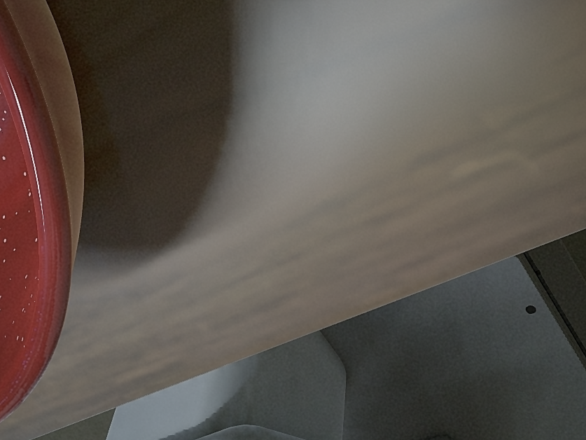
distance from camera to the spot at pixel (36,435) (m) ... 0.245
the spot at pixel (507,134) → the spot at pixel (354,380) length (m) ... 0.665
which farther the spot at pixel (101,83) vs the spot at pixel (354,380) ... spot at pixel (354,380)
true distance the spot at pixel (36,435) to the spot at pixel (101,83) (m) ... 0.134
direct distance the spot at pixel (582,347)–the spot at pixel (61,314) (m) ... 0.670
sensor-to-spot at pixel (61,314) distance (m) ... 0.130
